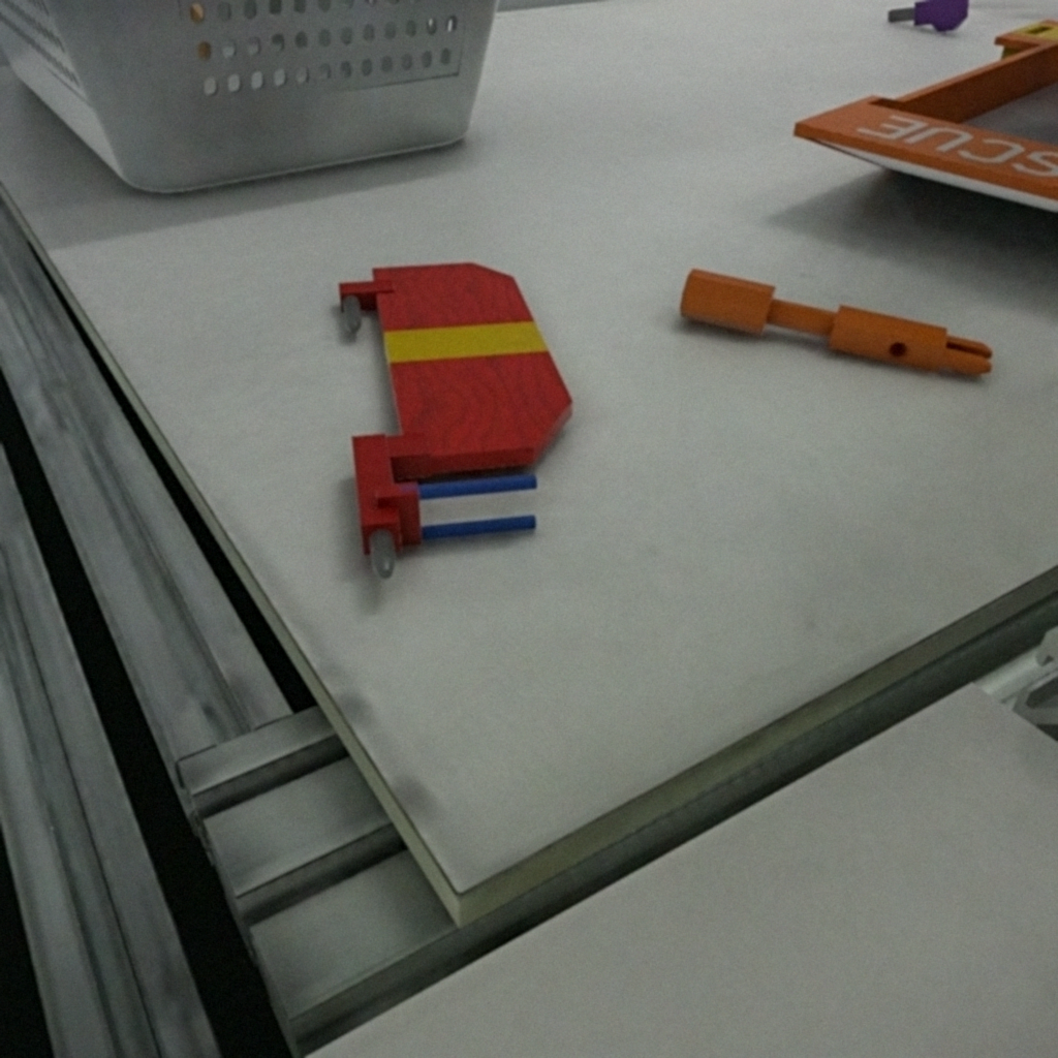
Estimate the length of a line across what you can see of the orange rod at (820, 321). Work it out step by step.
Real span ≈ 11.0 cm
Edge pixels: (682, 291), (988, 359)
Apparent span = sqrt((988 - 682)^2 + (359 - 291)^2) = 313 px
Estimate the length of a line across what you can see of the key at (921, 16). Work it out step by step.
Real span ≈ 6.8 cm
Edge pixels: (887, 16), (968, 16)
Apparent span = 968 - 887 = 81 px
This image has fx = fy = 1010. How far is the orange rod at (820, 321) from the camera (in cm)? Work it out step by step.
Depth = focal length * real span / apparent span = 1010 * 11.0 / 313 = 35.5 cm
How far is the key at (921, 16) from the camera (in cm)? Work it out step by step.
Depth = focal length * real span / apparent span = 1010 * 6.8 / 81 = 84.8 cm
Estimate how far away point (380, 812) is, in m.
0.224
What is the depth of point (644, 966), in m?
0.177
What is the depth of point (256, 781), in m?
0.239
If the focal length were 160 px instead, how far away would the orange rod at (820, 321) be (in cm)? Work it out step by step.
Depth = focal length * real span / apparent span = 160 * 11.0 / 313 = 5.6 cm
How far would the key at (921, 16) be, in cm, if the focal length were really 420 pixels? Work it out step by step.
Depth = focal length * real span / apparent span = 420 * 6.8 / 81 = 35.3 cm
